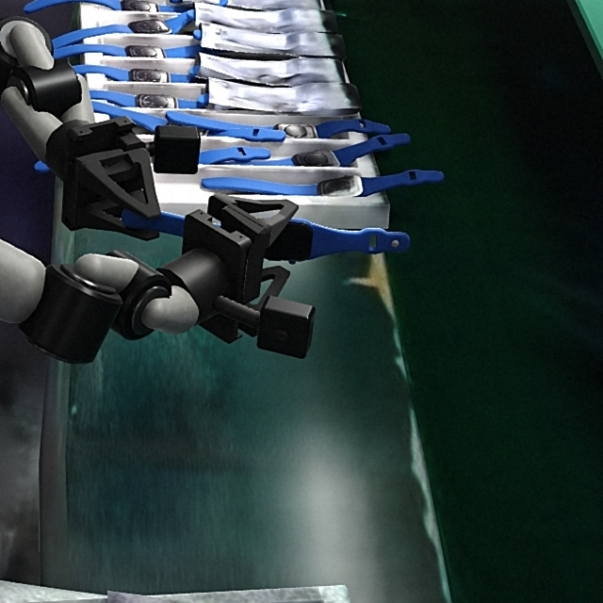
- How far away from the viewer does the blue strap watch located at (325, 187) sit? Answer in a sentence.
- I'd say 1.8 m.
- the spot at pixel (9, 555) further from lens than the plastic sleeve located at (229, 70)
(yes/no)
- Yes
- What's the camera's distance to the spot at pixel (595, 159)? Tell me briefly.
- Looks like 2.0 m.
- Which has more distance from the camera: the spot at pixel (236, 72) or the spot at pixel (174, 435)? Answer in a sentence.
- That would be the spot at pixel (236, 72).
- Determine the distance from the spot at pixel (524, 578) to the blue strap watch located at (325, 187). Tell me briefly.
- Estimated: 0.6 m.
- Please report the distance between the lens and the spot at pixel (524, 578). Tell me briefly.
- Somewhere near 1.4 m.
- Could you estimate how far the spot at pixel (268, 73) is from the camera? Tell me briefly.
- Close to 2.0 m.
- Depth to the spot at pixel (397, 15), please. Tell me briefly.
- Somewhere near 2.2 m.
